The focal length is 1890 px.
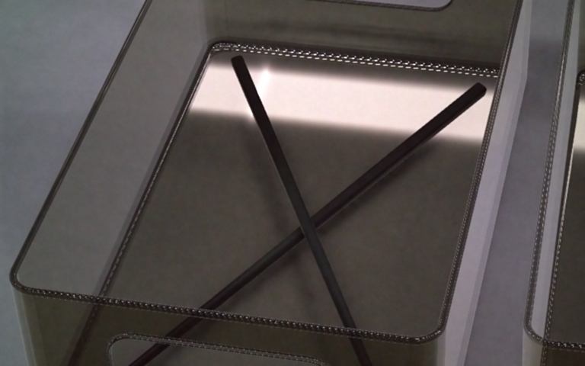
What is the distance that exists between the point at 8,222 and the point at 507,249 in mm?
211

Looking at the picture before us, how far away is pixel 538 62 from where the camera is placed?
2.881 ft

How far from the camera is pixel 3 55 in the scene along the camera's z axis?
898mm

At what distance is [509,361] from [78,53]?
282 millimetres

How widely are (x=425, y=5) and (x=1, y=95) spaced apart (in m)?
0.208

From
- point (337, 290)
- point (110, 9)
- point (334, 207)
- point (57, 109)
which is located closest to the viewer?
point (337, 290)

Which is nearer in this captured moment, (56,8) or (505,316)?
(505,316)

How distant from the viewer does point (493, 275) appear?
76.7 centimetres

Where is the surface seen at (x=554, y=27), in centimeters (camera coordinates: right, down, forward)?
(12.5, -7.4, 89.9)

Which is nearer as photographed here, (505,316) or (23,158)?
(505,316)

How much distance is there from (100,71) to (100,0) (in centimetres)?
5.9

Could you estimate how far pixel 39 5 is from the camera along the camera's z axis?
929 millimetres

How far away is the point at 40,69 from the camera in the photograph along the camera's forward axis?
34.99 inches

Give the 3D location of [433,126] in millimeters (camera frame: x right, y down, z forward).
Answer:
(61, -25, 827)

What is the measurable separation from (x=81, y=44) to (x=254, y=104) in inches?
4.27

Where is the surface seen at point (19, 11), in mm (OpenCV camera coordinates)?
(-134, -84, 926)

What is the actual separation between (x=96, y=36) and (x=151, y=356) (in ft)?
0.752

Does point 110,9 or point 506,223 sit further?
point 110,9

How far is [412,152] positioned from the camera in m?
0.820

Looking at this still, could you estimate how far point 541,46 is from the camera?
2.911 ft

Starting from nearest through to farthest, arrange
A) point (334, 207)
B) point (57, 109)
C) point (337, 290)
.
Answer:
point (337, 290)
point (334, 207)
point (57, 109)

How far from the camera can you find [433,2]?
3.014ft

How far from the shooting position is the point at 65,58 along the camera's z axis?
2.935 feet
